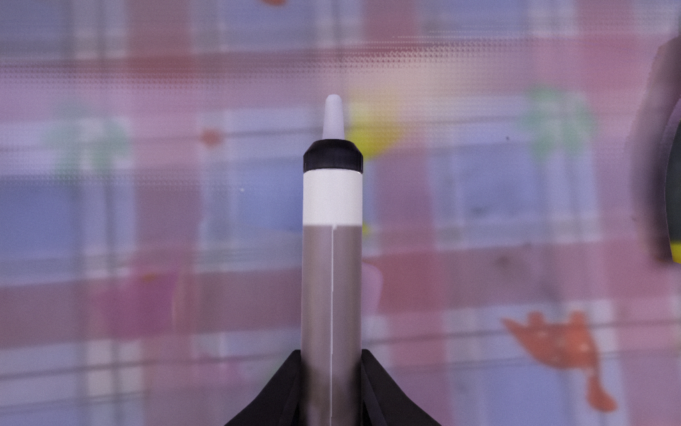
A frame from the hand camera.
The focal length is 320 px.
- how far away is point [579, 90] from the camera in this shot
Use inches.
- 6.1 inches
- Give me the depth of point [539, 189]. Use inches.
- 6.0 inches
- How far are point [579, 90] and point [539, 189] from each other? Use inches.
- 2.1 inches
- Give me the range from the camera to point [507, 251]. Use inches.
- 5.9 inches
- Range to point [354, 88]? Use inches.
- 6.0 inches
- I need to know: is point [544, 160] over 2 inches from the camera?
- yes
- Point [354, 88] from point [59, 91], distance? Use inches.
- 5.3 inches
